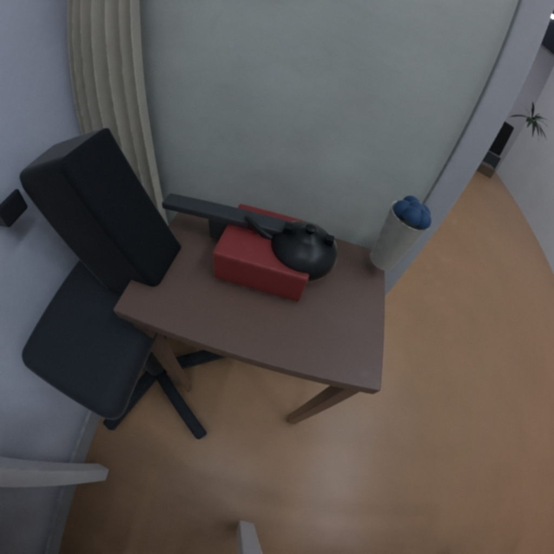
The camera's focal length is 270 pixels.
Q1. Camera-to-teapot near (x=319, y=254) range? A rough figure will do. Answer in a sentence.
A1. That's 15 in.

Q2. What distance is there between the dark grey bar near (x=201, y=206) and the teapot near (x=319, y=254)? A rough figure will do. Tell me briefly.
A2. Looks like 8 in.

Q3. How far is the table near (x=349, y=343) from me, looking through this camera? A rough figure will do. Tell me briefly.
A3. 16 in or so.

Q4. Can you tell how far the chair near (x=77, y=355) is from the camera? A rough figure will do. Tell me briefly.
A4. Around 15 in.

